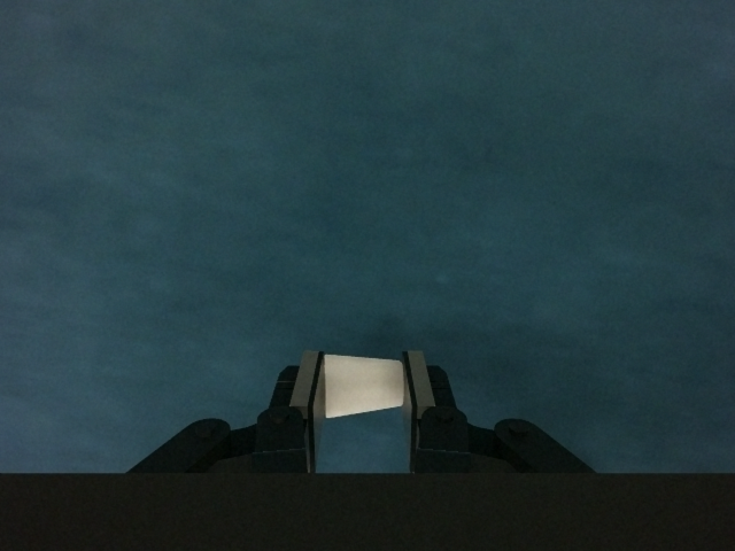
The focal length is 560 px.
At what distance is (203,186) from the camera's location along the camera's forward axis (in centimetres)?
20.3

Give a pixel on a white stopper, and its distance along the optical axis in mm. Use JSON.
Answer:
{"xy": [369, 380], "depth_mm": 182}

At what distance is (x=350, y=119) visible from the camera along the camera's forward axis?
196 millimetres

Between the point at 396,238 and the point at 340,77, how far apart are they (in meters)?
0.060

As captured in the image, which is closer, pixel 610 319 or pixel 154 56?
pixel 154 56

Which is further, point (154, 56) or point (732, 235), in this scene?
point (732, 235)

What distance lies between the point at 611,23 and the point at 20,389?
0.262 m

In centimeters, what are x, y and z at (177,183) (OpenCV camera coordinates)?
(-6.9, -3.3, 20.3)

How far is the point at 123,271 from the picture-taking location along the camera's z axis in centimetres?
21.4

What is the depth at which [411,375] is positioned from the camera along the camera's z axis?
6.76 inches

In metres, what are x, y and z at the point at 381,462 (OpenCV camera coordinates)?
(0.006, 0.080, 0.242)

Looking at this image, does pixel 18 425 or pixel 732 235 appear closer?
pixel 732 235

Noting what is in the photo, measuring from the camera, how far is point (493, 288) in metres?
0.216

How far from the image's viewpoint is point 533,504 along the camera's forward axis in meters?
0.026

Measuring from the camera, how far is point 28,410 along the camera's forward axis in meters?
0.234

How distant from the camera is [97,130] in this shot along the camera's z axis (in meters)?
0.197

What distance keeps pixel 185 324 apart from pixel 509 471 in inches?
5.40

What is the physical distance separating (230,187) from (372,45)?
0.230ft
